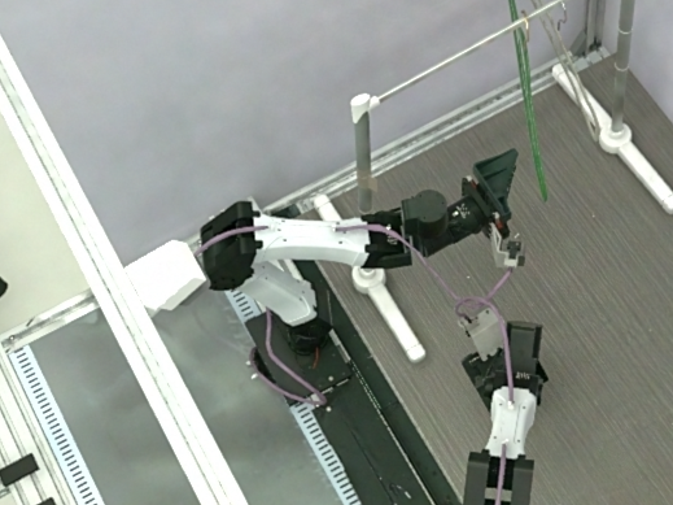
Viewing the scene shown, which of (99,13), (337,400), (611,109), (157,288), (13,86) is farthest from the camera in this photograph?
(611,109)

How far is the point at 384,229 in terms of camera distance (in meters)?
2.201

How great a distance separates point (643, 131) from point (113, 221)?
0.987m

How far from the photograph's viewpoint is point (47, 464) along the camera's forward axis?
253.1cm

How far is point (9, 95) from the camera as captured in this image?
65.70 inches

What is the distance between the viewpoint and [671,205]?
2590 millimetres

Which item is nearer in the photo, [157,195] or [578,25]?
[157,195]

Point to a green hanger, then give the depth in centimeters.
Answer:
(524, 73), 229.3 centimeters

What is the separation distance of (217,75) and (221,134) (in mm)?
162

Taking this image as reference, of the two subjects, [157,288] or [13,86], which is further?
[13,86]

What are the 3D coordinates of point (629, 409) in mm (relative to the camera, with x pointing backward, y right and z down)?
(-2450, 497, 267)

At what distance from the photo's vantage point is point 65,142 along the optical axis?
2.320 metres

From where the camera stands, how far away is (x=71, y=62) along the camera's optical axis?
2.175 m

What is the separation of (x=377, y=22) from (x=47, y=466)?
0.945 metres

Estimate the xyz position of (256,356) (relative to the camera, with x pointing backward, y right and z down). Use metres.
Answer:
(-2.572, -0.141, 0.182)

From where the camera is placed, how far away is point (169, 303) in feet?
5.015

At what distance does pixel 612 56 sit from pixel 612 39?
0.033m

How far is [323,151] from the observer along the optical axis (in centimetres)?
271.6
